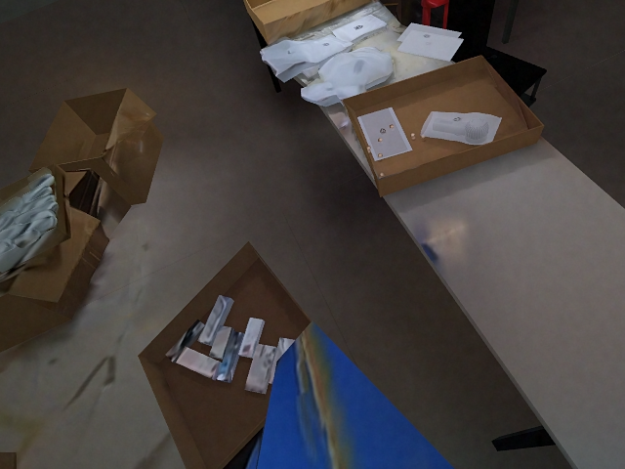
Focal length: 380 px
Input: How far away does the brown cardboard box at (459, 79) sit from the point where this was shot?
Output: That's 1.1 m.
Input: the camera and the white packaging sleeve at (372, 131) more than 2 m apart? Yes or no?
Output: No
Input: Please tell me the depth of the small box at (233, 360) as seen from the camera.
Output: I'd estimate 1.2 m.
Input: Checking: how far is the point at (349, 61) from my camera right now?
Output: Close to 1.2 m.
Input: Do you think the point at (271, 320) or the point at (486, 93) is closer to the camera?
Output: The point at (486, 93) is closest.
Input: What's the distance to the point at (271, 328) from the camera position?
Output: Approximately 1.3 m.
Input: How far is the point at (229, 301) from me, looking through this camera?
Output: The camera is 1.3 m from the point at (229, 301).
